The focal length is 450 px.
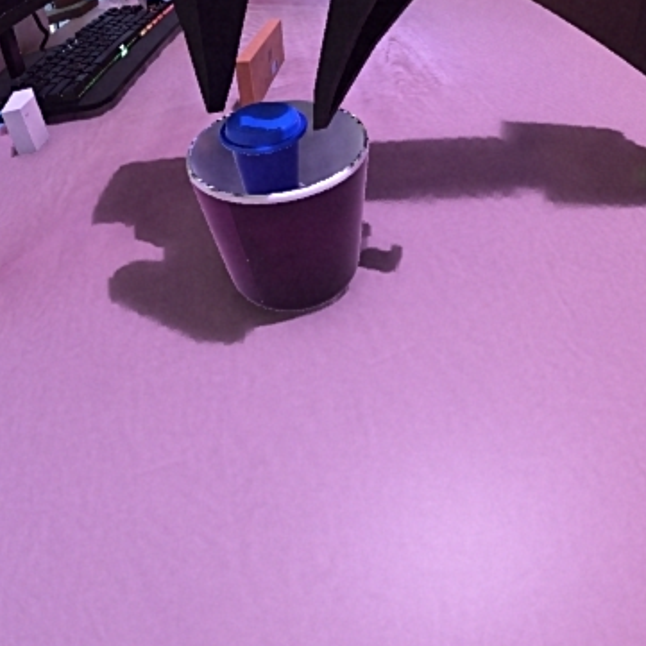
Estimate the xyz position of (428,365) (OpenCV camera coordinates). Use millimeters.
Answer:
(47, 20, 196)

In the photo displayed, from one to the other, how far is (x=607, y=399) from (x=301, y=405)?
0.138m

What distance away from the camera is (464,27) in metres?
0.466

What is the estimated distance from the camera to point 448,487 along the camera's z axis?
0.164 meters

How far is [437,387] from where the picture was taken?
0.190 meters

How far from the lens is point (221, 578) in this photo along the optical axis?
0.489 ft

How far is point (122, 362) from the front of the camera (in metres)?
0.208

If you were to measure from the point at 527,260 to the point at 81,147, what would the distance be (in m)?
0.368

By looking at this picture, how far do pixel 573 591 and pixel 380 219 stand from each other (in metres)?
0.216

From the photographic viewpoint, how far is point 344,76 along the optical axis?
150 millimetres

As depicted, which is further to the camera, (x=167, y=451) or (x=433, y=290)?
(x=433, y=290)

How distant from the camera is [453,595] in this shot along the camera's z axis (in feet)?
0.455

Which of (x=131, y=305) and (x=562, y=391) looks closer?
(x=562, y=391)

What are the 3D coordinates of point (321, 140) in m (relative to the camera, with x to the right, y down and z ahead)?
(-0.002, -0.090, 0.208)

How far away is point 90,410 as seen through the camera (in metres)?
0.193

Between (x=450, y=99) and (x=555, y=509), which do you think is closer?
(x=555, y=509)

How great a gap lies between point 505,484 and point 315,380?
0.092 meters

